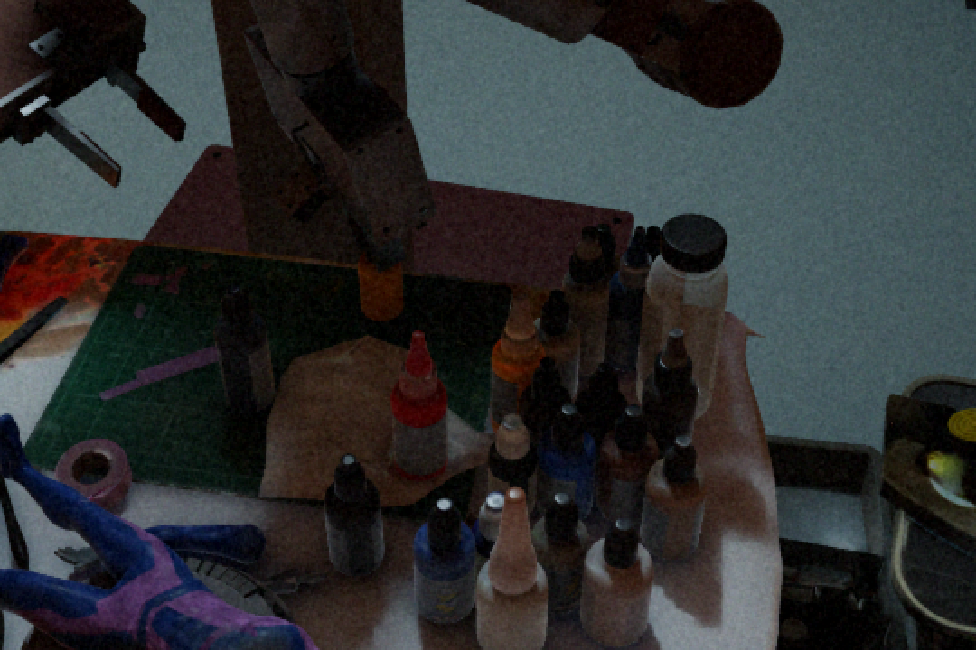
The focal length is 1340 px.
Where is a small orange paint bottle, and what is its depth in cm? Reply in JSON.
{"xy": [385, 287], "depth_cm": 94.0}
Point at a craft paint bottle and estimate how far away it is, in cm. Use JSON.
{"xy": [671, 540], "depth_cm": 79.4}
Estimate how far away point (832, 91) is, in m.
2.399
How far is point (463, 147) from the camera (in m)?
2.287
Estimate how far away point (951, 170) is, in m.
2.215
